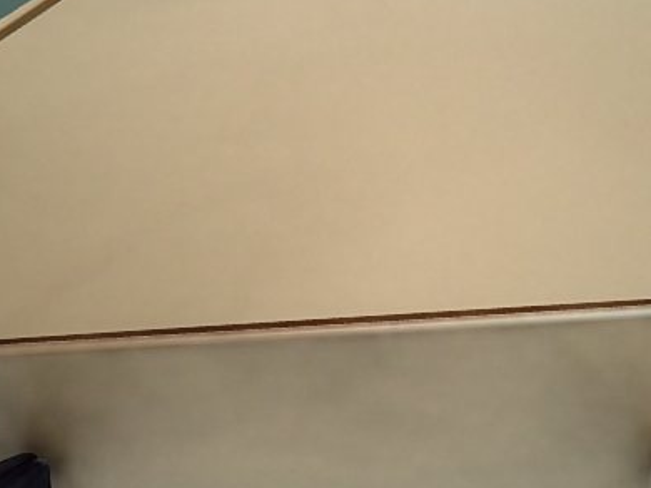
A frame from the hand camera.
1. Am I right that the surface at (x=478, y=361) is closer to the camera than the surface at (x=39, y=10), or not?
yes
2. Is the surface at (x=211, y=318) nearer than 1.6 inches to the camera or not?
no
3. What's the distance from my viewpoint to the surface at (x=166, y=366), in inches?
2.8
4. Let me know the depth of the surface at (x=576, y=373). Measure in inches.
2.7
